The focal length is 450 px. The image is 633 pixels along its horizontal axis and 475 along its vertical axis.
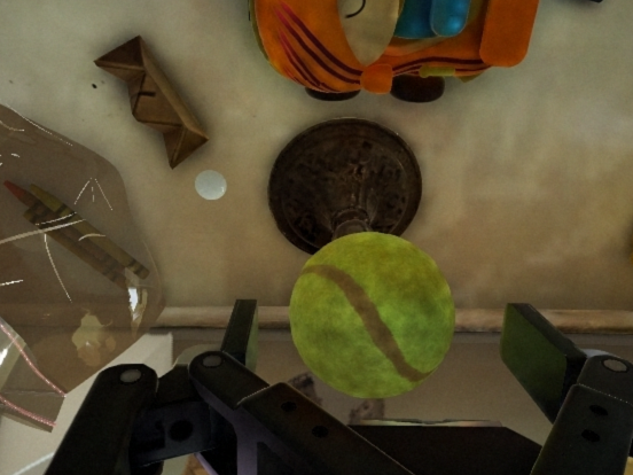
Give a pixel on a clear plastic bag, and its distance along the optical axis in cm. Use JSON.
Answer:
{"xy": [8, 241], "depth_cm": 19.9}

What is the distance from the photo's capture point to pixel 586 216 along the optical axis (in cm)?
29.7

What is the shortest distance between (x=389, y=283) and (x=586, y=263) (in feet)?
0.743

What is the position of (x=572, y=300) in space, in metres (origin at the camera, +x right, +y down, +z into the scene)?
(0.182, 0.044, 0.332)

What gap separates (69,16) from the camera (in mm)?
227

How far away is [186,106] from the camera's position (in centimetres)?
25.0

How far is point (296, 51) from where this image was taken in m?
0.191

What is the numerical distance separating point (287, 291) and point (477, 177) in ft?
0.479

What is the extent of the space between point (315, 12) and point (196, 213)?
151 mm

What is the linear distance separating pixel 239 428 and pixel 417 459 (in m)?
0.036

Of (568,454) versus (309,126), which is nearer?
(568,454)

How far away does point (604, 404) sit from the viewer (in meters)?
0.094

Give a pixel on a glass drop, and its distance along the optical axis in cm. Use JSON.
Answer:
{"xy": [211, 181], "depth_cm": 26.7}

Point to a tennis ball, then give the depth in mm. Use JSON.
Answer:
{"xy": [349, 334], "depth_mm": 153}

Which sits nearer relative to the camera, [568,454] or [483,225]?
[568,454]

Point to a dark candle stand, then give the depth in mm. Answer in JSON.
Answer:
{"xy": [349, 180], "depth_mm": 256}

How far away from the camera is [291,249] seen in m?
0.302

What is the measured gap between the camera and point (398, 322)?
0.151m

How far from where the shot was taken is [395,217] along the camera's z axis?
278 millimetres

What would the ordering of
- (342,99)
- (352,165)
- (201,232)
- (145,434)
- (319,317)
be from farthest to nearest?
(201,232), (352,165), (342,99), (319,317), (145,434)

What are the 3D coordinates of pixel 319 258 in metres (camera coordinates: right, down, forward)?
(0.001, 0.008, 0.171)
